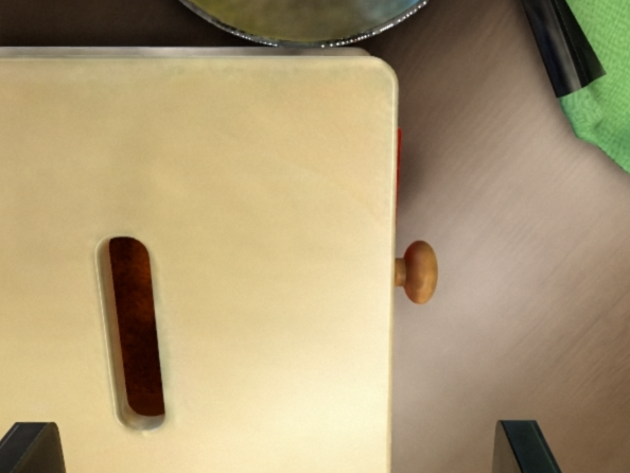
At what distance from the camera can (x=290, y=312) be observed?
7.98 inches

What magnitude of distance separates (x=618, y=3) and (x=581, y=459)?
0.203 m

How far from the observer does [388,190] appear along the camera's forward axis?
0.193m

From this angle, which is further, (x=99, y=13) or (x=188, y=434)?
(x=99, y=13)

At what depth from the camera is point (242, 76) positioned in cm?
18.6

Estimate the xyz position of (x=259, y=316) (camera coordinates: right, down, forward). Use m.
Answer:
(-0.015, 0.023, 0.203)

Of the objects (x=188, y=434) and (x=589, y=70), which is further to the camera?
(x=589, y=70)

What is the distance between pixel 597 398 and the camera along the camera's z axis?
1.071 feet

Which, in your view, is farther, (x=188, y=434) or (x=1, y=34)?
(x=1, y=34)

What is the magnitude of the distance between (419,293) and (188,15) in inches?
5.51

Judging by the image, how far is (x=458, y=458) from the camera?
33.7cm

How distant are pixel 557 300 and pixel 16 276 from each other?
220 mm

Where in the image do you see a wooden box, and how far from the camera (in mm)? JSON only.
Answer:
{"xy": [70, 137], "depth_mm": 190}

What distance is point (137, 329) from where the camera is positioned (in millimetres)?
252

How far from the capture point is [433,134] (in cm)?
29.8

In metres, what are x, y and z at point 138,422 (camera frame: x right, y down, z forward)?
(-0.053, 0.056, 0.218)

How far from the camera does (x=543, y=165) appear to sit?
0.983 feet

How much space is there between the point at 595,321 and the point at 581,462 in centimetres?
7.3
